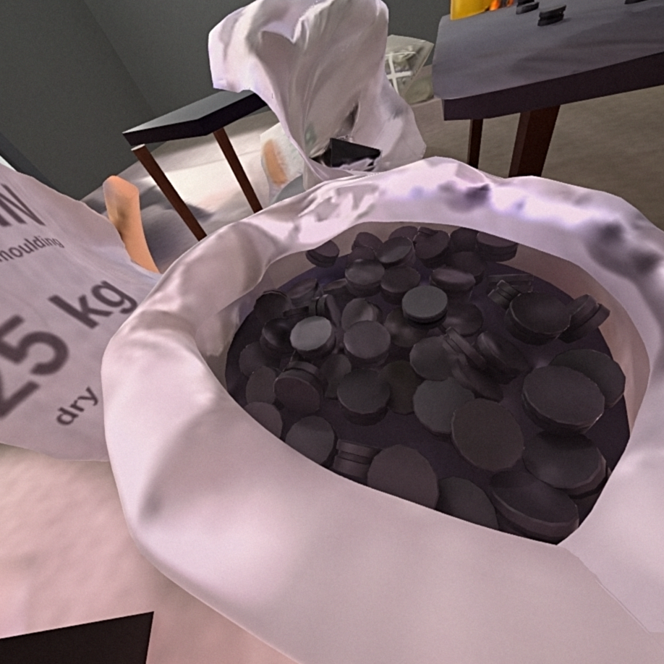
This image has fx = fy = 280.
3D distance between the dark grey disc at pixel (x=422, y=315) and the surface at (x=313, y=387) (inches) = 3.7
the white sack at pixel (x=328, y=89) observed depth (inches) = 19.1
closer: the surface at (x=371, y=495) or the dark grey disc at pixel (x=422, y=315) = surface at (x=371, y=495)
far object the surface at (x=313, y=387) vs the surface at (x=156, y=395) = surface at (x=313, y=387)
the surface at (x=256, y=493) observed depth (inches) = 3.9
